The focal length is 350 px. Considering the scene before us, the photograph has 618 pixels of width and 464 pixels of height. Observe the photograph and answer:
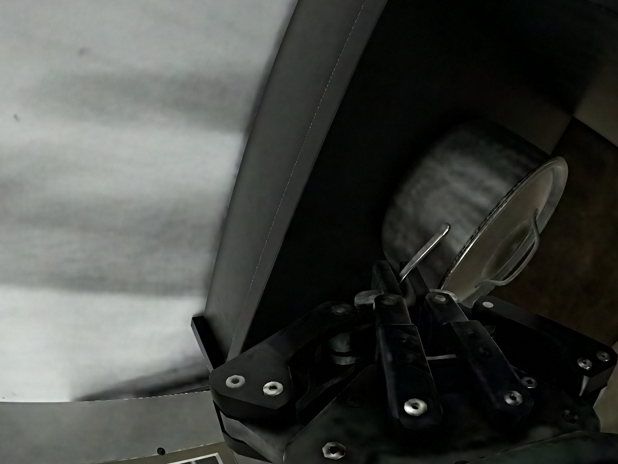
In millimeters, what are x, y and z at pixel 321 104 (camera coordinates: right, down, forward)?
(5, -53, 137)

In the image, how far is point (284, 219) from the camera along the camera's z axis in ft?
0.528

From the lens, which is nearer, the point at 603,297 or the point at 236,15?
the point at 236,15

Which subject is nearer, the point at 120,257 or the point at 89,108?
the point at 89,108

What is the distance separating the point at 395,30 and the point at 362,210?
93 mm

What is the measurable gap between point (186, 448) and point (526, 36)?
0.966 feet

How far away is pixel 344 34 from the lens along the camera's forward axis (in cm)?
13.6

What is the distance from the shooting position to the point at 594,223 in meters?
0.246

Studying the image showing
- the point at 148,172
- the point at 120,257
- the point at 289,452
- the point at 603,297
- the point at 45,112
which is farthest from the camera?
the point at 603,297

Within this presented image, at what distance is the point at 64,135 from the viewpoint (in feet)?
0.480

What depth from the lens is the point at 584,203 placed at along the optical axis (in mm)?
253

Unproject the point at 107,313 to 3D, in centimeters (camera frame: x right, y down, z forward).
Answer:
(-16.1, 6.3, 23.7)

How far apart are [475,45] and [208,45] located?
0.136 m

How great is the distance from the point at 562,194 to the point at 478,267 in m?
0.201

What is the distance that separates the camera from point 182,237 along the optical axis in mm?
233

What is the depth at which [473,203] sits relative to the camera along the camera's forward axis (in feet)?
0.451

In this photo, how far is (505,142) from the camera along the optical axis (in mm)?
146

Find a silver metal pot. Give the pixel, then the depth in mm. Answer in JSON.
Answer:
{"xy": [469, 151], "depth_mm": 148}
